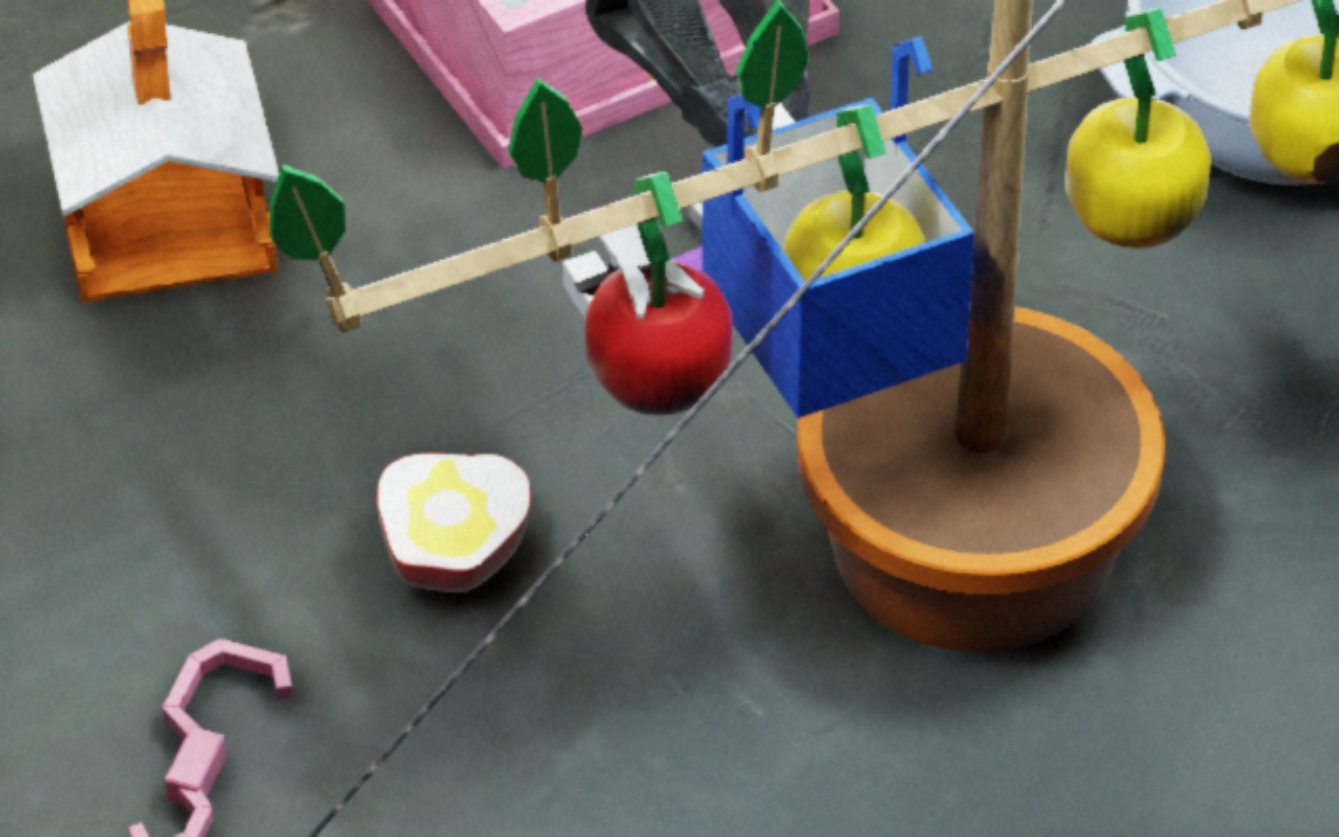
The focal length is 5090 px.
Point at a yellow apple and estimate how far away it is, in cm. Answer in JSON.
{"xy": [1147, 201], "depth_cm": 163.5}
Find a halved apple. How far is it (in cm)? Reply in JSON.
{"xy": [478, 505], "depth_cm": 173.6}
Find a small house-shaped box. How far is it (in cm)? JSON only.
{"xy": [180, 132], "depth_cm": 180.2}
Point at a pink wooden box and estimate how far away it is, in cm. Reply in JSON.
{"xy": [465, 107], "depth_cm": 189.3}
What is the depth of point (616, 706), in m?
1.71
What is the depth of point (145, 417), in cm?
179.8
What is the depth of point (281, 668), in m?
1.71
